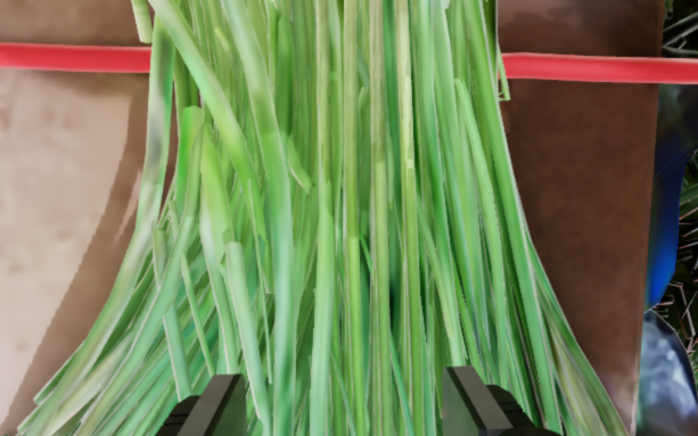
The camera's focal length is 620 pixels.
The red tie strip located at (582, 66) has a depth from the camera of 27.1 cm.
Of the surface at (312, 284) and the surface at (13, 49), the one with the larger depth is the surface at (13, 49).
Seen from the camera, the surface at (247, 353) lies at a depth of 22.3 cm.
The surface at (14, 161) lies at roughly 28.1 cm from the camera.
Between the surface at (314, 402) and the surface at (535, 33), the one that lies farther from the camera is the surface at (535, 33).
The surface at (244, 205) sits 22.6 cm from the camera.
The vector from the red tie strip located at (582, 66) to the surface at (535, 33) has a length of 2.5 cm.
